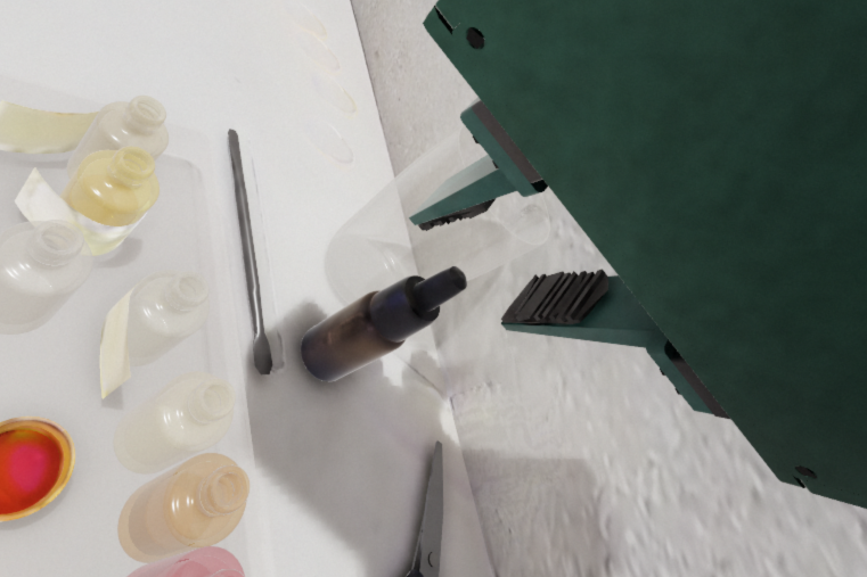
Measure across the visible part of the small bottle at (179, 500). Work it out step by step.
Real size ≈ 2.4 cm
Edge pixels: (165, 472), (202, 547)
Size in the image = √((202 − 165)² + (547 − 472)²) = 84 px
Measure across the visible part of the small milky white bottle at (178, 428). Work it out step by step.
Real size ≈ 2.3 cm
Edge pixels: (154, 392), (195, 453)
Size in the image = √((195 − 154)² + (453 − 392)²) = 73 px
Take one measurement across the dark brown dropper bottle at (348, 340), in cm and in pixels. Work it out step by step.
Real size ≈ 2.8 cm
Edge pixels: (334, 312), (362, 367)
Size in the image = √((362 − 334)² + (367 − 312)²) = 62 px
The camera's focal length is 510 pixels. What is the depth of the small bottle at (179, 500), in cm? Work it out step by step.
Depth = focal length × real size ÷ size in the image = 510 × 2.4 ÷ 84 = 14.6 cm
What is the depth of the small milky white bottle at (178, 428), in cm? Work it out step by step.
Depth = focal length × real size ÷ size in the image = 510 × 2.3 ÷ 73 = 16.1 cm
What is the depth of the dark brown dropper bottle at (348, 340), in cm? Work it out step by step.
Depth = focal length × real size ÷ size in the image = 510 × 2.8 ÷ 62 = 23.0 cm
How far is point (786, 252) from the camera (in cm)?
8.6
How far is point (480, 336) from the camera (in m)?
0.297
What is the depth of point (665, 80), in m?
0.079
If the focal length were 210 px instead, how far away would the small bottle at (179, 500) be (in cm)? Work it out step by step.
Depth = focal length × real size ÷ size in the image = 210 × 2.4 ÷ 84 = 6.0 cm
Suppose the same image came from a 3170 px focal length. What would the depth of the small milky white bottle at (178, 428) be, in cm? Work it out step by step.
Depth = focal length × real size ÷ size in the image = 3170 × 2.3 ÷ 73 = 99.9 cm
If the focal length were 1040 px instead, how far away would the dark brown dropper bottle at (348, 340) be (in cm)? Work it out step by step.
Depth = focal length × real size ÷ size in the image = 1040 × 2.8 ÷ 62 = 47.0 cm
